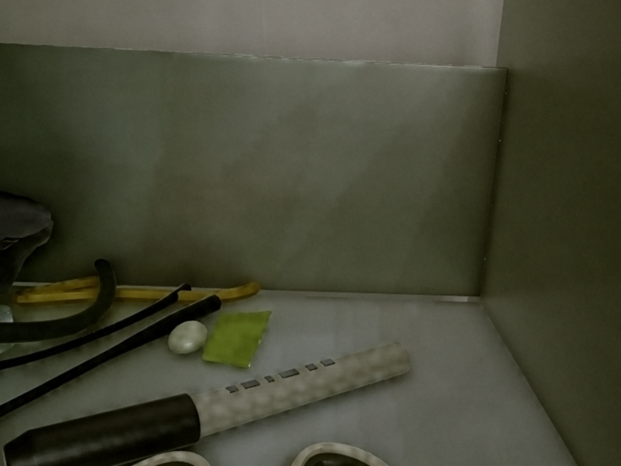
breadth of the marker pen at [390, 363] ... 1.2 cm.
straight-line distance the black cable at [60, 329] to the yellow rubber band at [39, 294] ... 5.7 cm.
